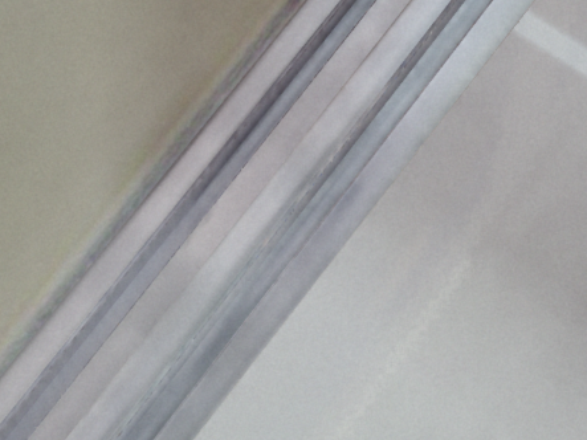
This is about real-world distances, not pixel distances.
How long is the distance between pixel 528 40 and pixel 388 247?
6.8 cm

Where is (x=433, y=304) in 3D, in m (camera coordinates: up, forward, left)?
(-0.021, 0.222, -0.036)

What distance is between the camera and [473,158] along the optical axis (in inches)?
9.10

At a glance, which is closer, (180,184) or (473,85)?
(473,85)

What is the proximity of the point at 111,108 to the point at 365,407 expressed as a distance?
0.106 meters

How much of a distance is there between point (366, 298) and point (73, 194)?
91 mm

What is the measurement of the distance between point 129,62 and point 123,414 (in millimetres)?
92

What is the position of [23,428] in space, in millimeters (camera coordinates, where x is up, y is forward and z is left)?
(-64, 275, 82)

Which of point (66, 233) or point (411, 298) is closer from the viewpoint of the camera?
point (411, 298)

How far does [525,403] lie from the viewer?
0.694ft

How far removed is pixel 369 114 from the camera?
0.253 m

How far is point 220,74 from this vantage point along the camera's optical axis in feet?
0.946

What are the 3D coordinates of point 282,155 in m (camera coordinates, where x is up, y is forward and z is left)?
(0.020, 0.278, 0.003)

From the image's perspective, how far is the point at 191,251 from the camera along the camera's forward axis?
0.274m

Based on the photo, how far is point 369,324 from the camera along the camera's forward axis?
22.3 cm

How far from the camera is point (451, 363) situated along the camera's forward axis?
21.7cm

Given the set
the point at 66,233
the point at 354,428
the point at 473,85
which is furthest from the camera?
the point at 66,233

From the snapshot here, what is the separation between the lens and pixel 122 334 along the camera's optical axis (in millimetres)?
269

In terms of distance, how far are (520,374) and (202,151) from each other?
0.405 feet

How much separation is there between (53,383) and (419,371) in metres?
0.121

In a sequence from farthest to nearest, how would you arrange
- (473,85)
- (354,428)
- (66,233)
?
1. (66,233)
2. (473,85)
3. (354,428)

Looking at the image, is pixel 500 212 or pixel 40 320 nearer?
pixel 500 212

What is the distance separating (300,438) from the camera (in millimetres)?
218
